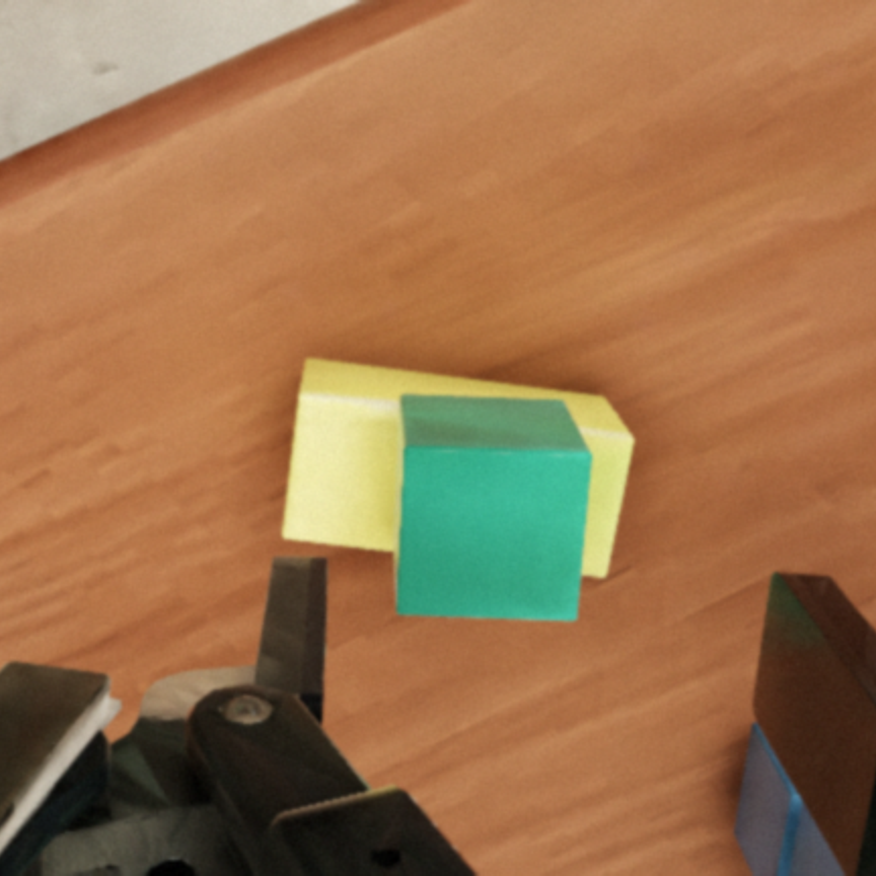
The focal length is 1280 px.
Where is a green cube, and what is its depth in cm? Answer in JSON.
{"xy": [495, 524], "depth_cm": 19.9}
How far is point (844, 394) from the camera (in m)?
0.26
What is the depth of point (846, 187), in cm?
24.4
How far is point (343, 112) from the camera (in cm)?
23.8
